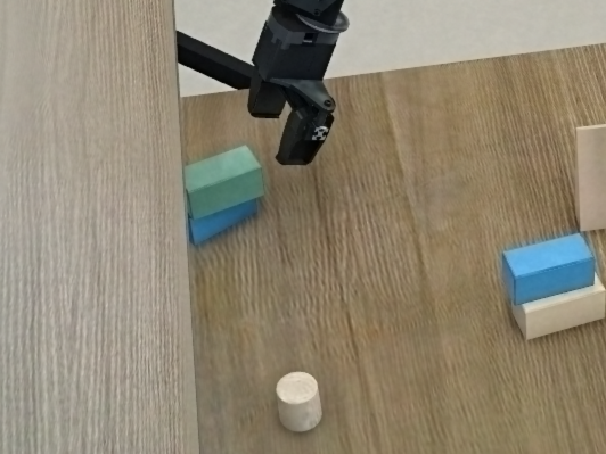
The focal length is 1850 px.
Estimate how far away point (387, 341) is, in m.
1.357
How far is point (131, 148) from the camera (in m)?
1.329
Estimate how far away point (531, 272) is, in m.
1.321
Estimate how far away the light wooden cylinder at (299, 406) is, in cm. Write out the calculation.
True size: about 4.1 cm
Edge pixels: (294, 372), (303, 431)
Size in pixels = sqrt((303 - 294)^2 + (431 - 372)^2) = 60 px
Depth = focal length * true size / size in pixels = 1850 * 4.1 / 60 = 126.4 cm
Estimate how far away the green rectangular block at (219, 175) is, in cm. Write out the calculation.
True size: about 4.2 cm
Edge pixels: (212, 155), (230, 206)
Size in pixels = sqrt((230 - 212)^2 + (206 - 155)^2) = 54 px
Depth = focal length * true size / size in pixels = 1850 * 4.2 / 54 = 143.9 cm
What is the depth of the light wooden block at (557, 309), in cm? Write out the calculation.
True size: about 6.9 cm
Edge pixels: (517, 323), (605, 293)
Size in pixels = sqrt((605 - 517)^2 + (323 - 293)^2) = 93 px
Depth = focal length * true size / size in pixels = 1850 * 6.9 / 93 = 137.3 cm
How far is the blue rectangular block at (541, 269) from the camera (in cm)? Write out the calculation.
True size: about 6.8 cm
Edge pixels: (503, 279), (594, 257)
Size in pixels = sqrt((594 - 503)^2 + (279 - 257)^2) = 94 px
Depth = focal length * true size / size in pixels = 1850 * 6.8 / 94 = 133.8 cm
